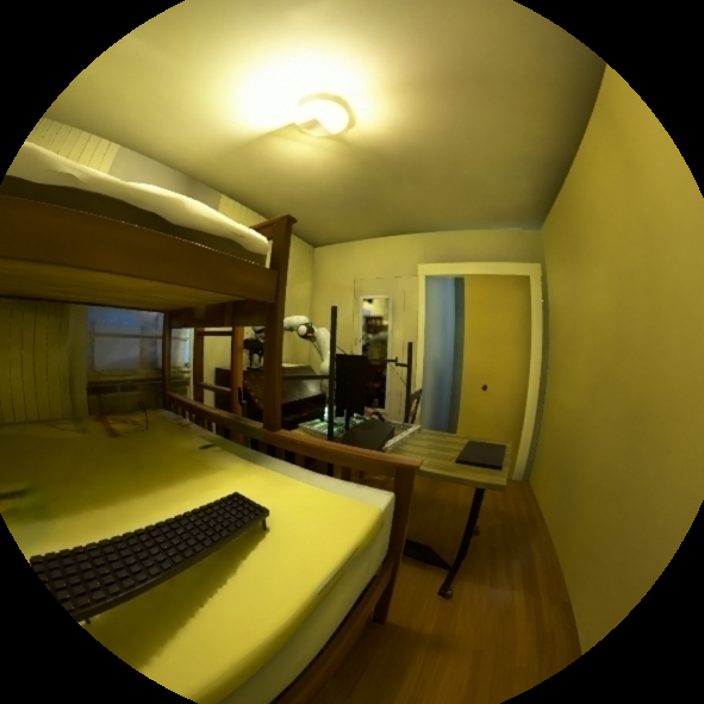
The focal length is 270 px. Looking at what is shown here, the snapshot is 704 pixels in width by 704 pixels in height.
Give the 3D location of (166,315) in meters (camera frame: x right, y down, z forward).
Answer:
(-1.196, -0.235, 1.409)

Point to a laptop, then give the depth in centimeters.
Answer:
(479, 458), 110.7 centimeters

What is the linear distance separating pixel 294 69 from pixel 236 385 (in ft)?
5.114

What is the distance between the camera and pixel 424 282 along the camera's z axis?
2.558 m

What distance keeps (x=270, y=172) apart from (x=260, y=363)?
66.57 inches

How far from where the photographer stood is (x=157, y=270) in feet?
1.762

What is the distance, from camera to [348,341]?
9.824 feet

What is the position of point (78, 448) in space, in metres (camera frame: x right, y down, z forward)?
(-1.064, 0.381, 0.584)

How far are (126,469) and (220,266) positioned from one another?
75.3 centimetres

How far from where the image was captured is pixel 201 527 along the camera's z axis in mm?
367

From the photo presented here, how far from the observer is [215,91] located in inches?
28.81

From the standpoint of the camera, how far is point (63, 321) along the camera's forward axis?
822 mm

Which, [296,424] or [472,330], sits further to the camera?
[472,330]

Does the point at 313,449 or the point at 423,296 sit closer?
the point at 313,449

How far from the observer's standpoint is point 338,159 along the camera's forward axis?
1446mm

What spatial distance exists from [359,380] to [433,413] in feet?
5.479

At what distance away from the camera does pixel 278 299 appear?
3.159 feet

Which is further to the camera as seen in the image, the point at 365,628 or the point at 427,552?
the point at 427,552
